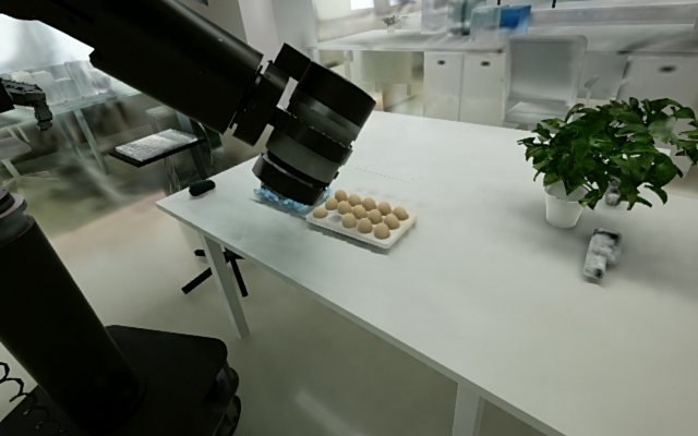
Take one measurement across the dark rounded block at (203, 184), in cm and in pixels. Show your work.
Physical span ≈ 9.4 cm
Opposite edges: (188, 192), (213, 181)
Span in pixels = √((213 - 188)² + (192 - 181)²) = 27 px
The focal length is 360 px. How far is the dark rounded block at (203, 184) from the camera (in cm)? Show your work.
Distance = focal length · physical span / span in pixels = 360 · 9.4 / 27 = 125.3 cm
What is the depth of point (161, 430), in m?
0.94
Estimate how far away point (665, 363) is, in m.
0.62
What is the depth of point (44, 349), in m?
0.79
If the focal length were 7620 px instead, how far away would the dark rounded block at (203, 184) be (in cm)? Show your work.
Distance = focal length · physical span / span in pixels = 7620 · 9.4 / 27 = 2652.9 cm
